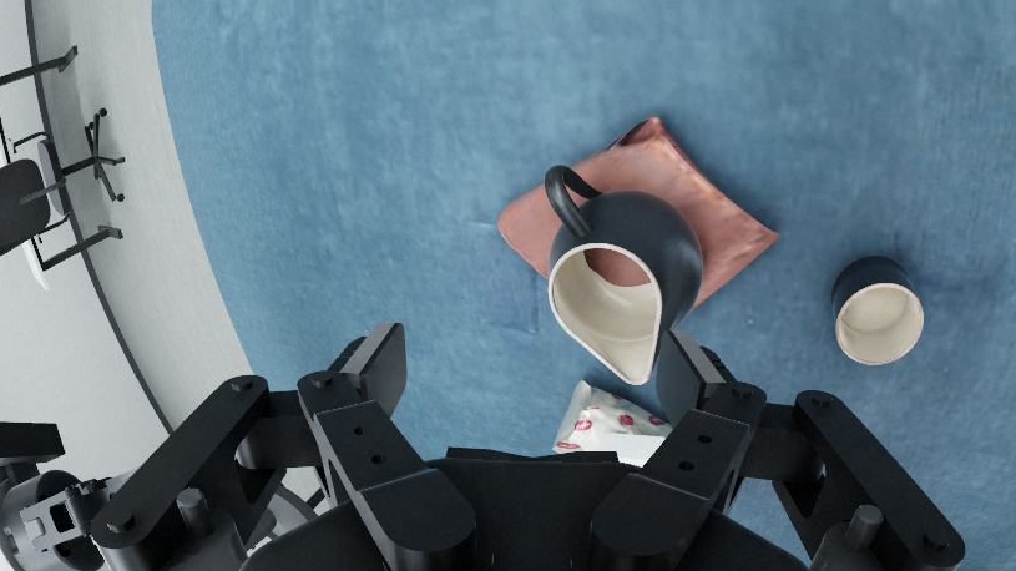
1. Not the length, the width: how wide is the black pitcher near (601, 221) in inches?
3.3 inches
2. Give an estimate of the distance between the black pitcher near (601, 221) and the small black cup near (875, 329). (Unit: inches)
8.0 inches
